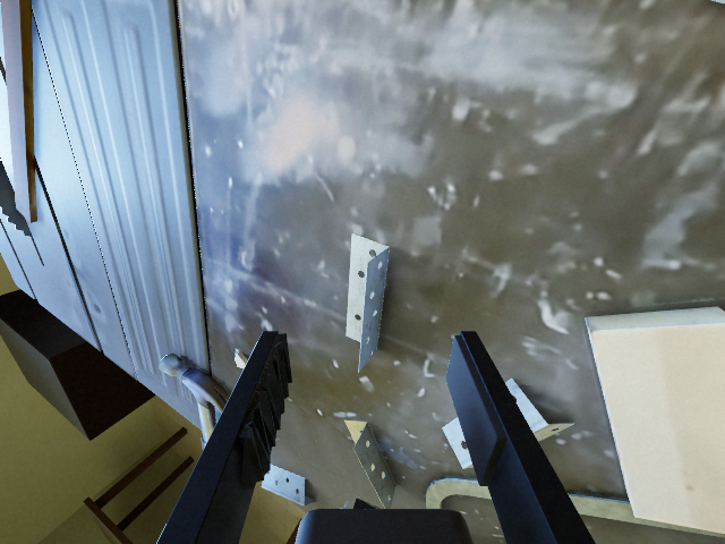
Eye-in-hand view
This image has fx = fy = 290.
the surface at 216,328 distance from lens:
0.357 metres.
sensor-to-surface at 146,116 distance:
0.271 metres.
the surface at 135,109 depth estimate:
0.276 metres.
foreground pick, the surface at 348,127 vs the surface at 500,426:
The surface at 500,426.
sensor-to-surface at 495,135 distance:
0.154 metres.
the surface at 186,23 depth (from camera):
0.214 metres.
